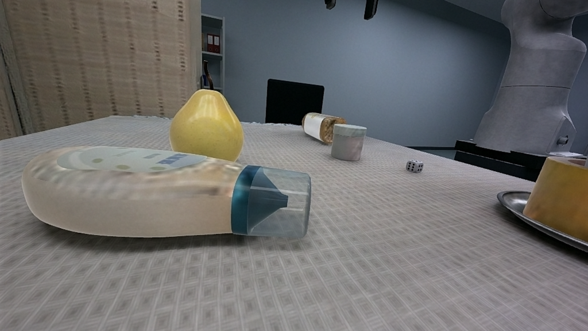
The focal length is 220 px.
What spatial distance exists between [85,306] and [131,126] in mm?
475

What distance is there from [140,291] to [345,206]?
0.147 metres

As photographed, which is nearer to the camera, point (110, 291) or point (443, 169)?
point (110, 291)

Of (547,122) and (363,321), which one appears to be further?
(547,122)

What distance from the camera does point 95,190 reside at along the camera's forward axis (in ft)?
0.336

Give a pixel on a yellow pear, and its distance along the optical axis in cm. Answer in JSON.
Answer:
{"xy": [203, 126], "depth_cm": 20.3}

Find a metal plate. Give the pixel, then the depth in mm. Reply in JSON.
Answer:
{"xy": [517, 199], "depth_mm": 221}

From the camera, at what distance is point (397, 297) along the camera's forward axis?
100 mm

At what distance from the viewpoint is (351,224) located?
6.24 inches

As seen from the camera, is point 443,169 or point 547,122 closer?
point 443,169

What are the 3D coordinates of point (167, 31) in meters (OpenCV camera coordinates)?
(-0.371, -0.393, 0.638)

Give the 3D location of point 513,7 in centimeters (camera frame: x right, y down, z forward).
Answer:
(50.0, -36.1, 49.5)

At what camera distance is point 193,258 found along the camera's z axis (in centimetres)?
11.2

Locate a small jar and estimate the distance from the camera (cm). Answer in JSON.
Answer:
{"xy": [340, 150], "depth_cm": 33.8}

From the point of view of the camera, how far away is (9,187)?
6.44 inches

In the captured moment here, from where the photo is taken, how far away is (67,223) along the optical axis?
0.105 metres

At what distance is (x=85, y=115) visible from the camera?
2.151 ft

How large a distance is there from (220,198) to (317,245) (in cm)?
6.4

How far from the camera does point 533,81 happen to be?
1.463 feet

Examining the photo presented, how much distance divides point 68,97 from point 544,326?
0.976 m

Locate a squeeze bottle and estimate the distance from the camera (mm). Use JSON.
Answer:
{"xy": [68, 179], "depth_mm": 105}
